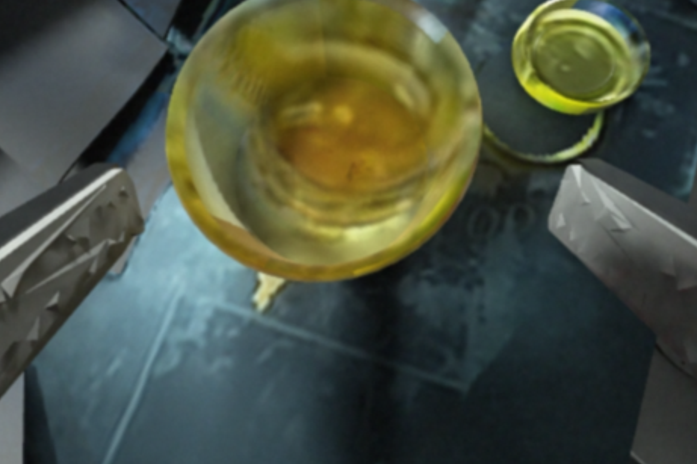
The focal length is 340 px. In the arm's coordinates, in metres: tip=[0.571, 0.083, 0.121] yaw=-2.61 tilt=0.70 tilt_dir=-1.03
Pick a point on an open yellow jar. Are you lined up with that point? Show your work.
Open yellow jar: pixel (324, 138)
Where the gripper would land, going straight down: (344, 215)
Offset right in the image ≈ -0.006 m
Offset up in the image ≈ 0.023 m
Image right, in the arm's axes = (cos(yaw), sin(yaw)) = (cos(-2.61), sin(-2.61)) = (-0.862, -0.507)
Image up, in the arm's axes = (-sin(yaw), cos(yaw)) = (0.507, -0.862)
Move = offset right × image right + offset up × image up = -0.006 × (-0.862, -0.507) + 0.023 × (0.507, -0.862) = (0.017, -0.017) m
New position = tip + move = (0.571, 0.083) + (0.017, -0.017) = (0.588, 0.066) m
Length of the move = √(0.017² + (-0.017)²) = 0.024 m
Lined up (within 0.02 m)? 0.024 ≥ 0.02, so no
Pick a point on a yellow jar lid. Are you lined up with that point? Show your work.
Yellow jar lid: pixel (611, 55)
Where the gripper would land, going straight down: (344, 215)
Offset right in the image ≈ 0.132 m
Offset up in the image ≈ 0.086 m
Image right, in the arm's axes = (cos(yaw), sin(yaw)) = (cos(-2.61), sin(-2.61)) = (-0.862, -0.507)
Image up, in the arm's axes = (-sin(yaw), cos(yaw)) = (0.507, -0.862)
Move = offset right × image right + offset up × image up = 0.132 × (-0.862, -0.507) + 0.086 × (0.507, -0.862) = (-0.070, -0.141) m
New position = tip + move = (0.571, 0.083) + (-0.070, -0.141) = (0.501, -0.058) m
Length of the move = √((-0.070)² + (-0.141)²) = 0.157 m
Lined up (within 0.02 m)? 0.157 ≥ 0.02, so no
